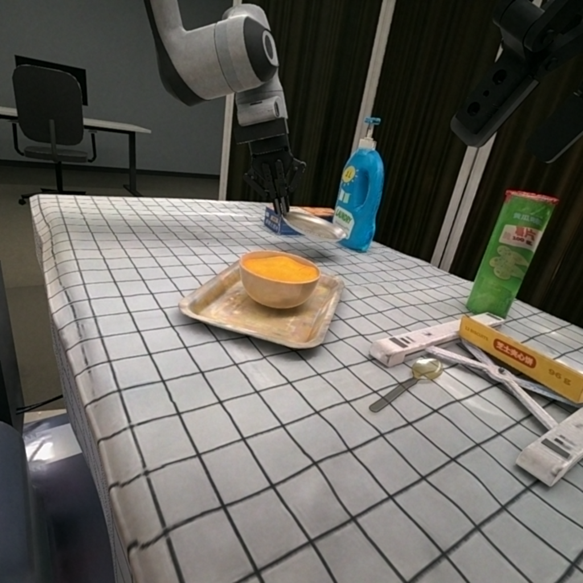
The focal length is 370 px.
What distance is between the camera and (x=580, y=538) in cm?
26.3

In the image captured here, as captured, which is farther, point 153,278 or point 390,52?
point 390,52

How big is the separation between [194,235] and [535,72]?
2.286 feet

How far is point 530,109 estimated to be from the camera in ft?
2.944

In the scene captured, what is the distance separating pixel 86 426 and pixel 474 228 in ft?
3.329

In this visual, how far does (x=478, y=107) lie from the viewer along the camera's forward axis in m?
0.187

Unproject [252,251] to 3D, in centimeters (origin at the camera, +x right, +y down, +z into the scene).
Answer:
(-5.8, -5.9, 55.0)

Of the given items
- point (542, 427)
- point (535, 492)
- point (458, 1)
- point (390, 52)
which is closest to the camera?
point (535, 492)

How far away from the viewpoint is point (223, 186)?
1.464 m

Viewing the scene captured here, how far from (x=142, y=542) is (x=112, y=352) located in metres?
0.201

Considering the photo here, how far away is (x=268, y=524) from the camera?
0.787 feet

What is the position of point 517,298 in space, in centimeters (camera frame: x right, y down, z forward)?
(65.5, 2.1, 107.0)

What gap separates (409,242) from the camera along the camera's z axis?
118.6cm

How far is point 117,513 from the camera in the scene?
0.799 feet

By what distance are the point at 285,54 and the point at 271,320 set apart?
1.173 m

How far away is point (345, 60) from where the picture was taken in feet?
4.200

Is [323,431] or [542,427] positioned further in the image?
[542,427]
